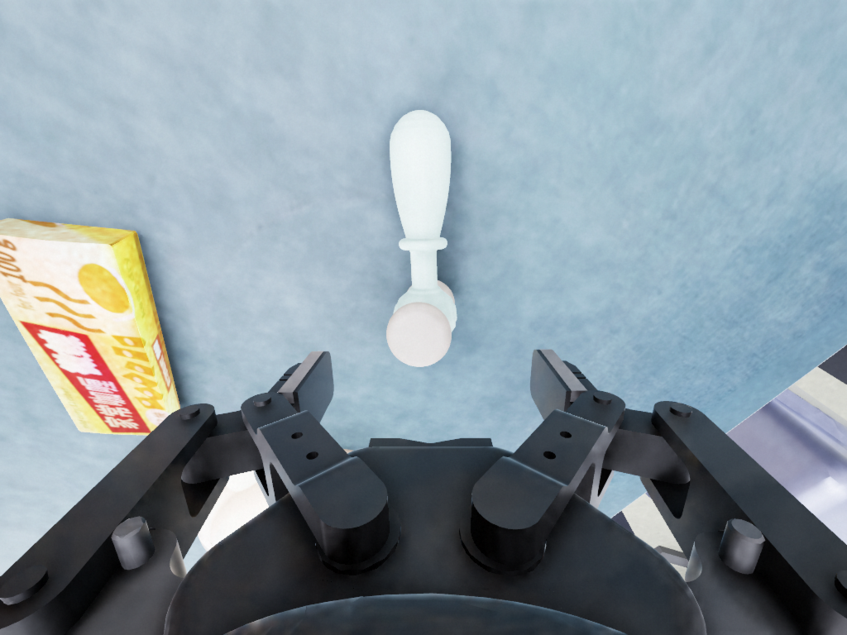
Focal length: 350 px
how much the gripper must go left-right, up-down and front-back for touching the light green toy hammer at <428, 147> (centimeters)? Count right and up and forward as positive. (-0.2, +9.4, +4.3)
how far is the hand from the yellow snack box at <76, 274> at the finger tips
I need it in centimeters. 20.7
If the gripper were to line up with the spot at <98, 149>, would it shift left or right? left
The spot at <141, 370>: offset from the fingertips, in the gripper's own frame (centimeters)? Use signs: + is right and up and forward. (-19.1, -3.6, +6.4)
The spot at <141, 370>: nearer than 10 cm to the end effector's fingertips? no
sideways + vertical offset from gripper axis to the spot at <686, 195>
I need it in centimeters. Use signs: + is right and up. (+15.7, +7.4)
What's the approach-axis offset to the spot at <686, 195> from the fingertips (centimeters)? 9.1
